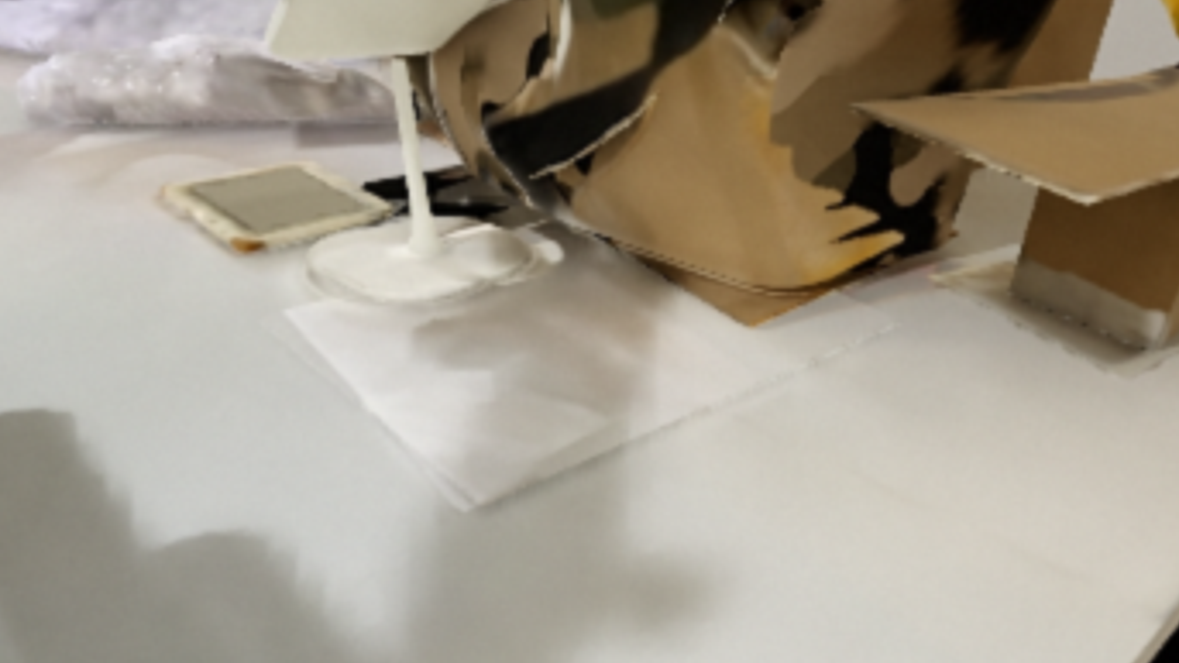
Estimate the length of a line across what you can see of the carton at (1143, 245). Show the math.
Real size ≈ 16.8 cm
Edges: (1124, 76), (1156, 350)
Size in the image = sqrt((1156 - 1124)^2 + (350 - 76)^2) = 276 px
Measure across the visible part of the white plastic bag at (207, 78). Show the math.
Real size ≈ 6.7 cm
Edges: (207, 34), (207, 120)
Size in the image = 120 - 34 = 86 px
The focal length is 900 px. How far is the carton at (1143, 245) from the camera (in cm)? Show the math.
Depth = focal length * real size / size in the image = 900 * 16.8 / 276 = 54.8 cm
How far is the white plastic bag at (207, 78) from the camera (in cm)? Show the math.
Depth = focal length * real size / size in the image = 900 * 6.7 / 86 = 70.1 cm
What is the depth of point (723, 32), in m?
0.43
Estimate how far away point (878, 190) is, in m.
0.55
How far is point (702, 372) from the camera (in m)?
0.48
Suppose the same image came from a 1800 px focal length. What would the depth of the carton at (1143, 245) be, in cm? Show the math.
Depth = focal length * real size / size in the image = 1800 * 16.8 / 276 = 109.6 cm
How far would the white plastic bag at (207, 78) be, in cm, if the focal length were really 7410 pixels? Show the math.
Depth = focal length * real size / size in the image = 7410 * 6.7 / 86 = 577.3 cm
